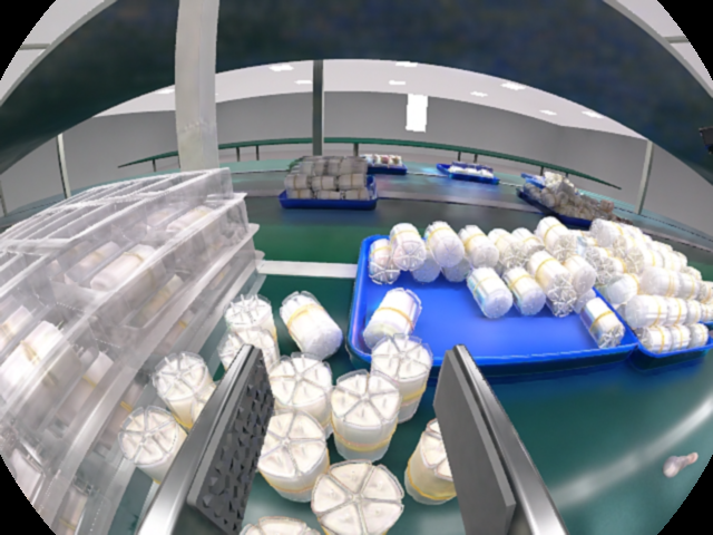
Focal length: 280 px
(1) Does the white upright post near (196, 56) fall at a range of less than 40 centimeters from the camera? Reply YES or NO.
Solution: YES
(2) What's the depth to the filled clear tray near (143, 318)? Report lengths in cm. No need to be exact. Digits only.
Solution: 14
(3) Compute the depth of the surface at (191, 124) in camera coordinates. Report lengths in cm. No need to be exact. Digits only.
Solution: 27
